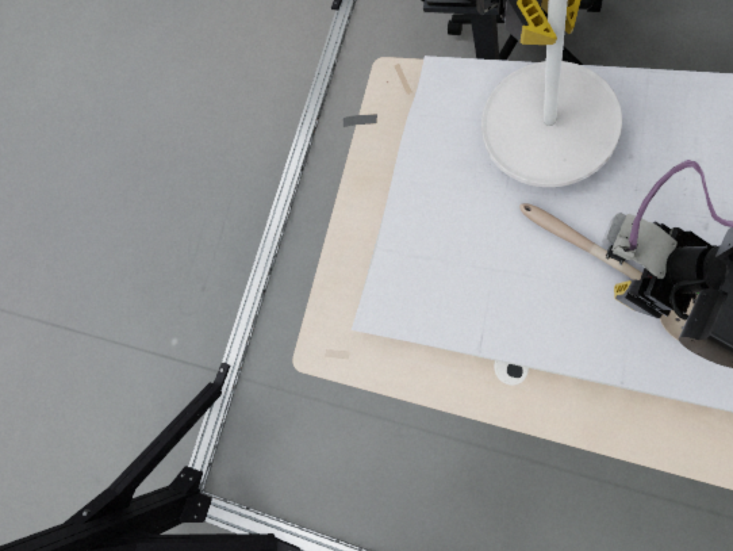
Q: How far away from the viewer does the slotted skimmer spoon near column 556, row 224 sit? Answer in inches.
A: 25.3 inches
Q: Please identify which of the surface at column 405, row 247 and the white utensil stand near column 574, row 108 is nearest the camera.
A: the white utensil stand near column 574, row 108
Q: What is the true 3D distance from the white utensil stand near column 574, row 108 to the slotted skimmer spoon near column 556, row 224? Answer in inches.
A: 7.1 inches
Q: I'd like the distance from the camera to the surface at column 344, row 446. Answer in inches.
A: 55.3 inches
